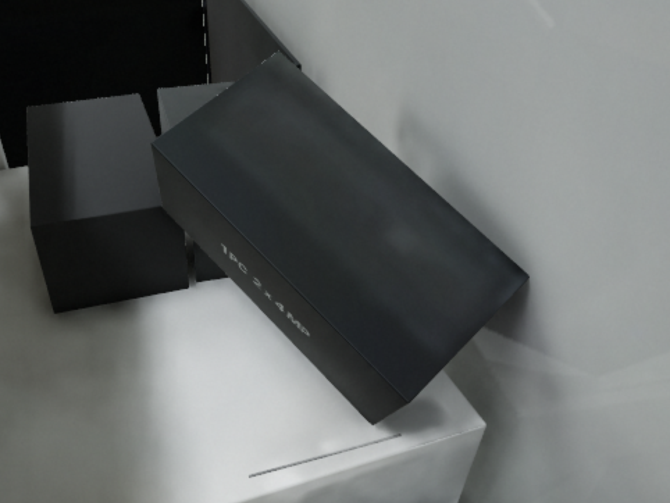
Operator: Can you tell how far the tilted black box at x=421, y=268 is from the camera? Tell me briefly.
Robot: I'd say 327 millimetres.
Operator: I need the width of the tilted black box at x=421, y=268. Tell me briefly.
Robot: 121 millimetres
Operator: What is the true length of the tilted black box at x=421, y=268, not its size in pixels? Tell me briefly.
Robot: 196 millimetres end to end.
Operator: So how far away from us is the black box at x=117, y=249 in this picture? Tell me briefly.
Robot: Somewhere near 433 millimetres.
